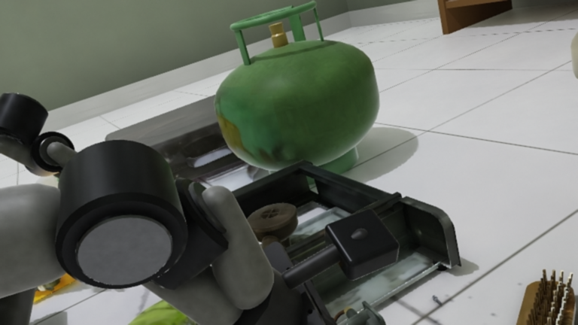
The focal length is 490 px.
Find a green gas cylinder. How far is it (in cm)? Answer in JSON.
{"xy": [303, 102], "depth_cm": 78.1}
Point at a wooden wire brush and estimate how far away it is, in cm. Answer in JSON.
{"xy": [557, 309], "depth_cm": 44.0}
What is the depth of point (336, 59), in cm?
81.5
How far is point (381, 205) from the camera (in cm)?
58.3
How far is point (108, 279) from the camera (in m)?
0.249
